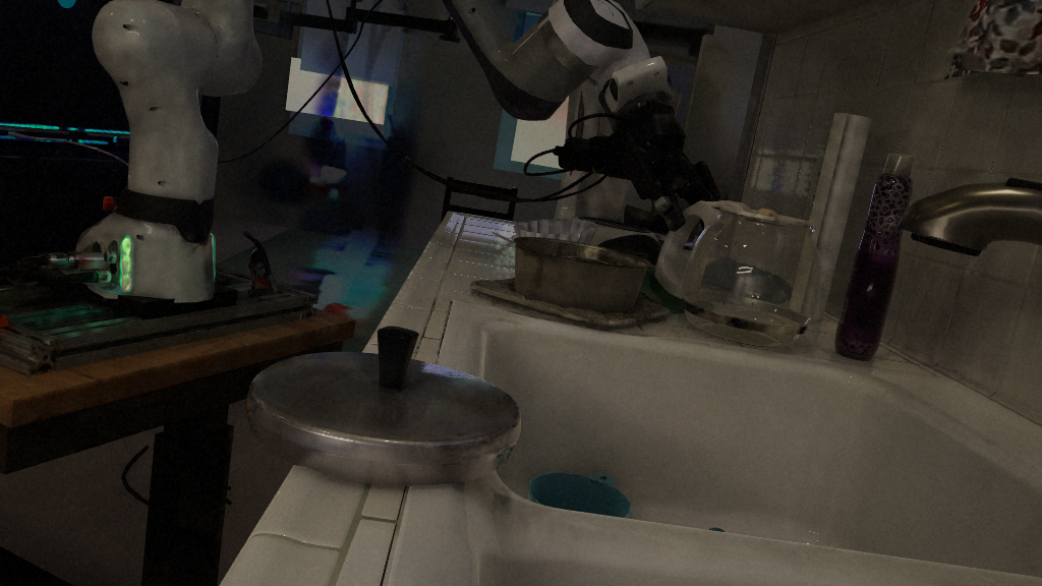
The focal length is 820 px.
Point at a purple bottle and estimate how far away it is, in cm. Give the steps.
Pixel: (875, 281)
Edges: (852, 359), (905, 154)
Apparent size = √((905 - 852)² + (359 - 154)²) = 212 px
Physical size ≈ 23.2 cm
Distance = focal length × physical size / apparent size = 820 × 23.2 / 212 = 89.7 cm
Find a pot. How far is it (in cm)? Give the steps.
Pixel: (575, 288)
Edges: (515, 266), (641, 285)
Apparent size = √((641 - 515)² + (285 - 266)²) = 127 px
Physical size ≈ 14.2 cm
Distance = focal length × physical size / apparent size = 820 × 14.2 / 127 = 91.7 cm
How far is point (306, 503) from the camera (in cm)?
37.1
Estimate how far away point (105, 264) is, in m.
1.119
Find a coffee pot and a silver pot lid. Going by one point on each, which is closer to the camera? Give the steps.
Coffee pot: pixel (734, 283), depth ≈ 87.2 cm
Silver pot lid: pixel (310, 423), depth ≈ 40.3 cm
Depths: 40.3 < 87.2
Answer: silver pot lid
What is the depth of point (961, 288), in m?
0.934
